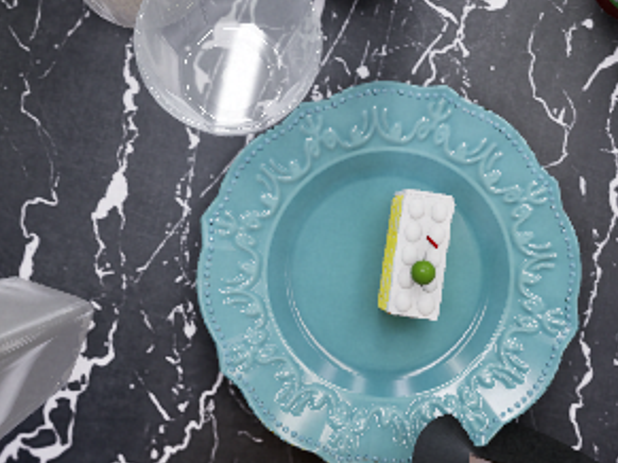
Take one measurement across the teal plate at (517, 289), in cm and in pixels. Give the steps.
Physical size ≈ 20.2 cm
Edges: (212, 336), (566, 214)
Apparent size = √((566 − 212)² + (336 − 214)²) = 374 px
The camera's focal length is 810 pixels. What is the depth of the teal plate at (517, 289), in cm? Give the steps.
Depth = focal length × physical size ÷ apparent size = 810 × 20.2 ÷ 374 = 43.7 cm
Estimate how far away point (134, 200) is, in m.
0.445
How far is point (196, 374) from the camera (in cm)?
44.4
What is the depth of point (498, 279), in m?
0.452
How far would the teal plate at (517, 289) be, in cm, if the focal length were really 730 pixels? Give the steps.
Depth = focal length × physical size ÷ apparent size = 730 × 20.2 ÷ 374 = 39.4 cm
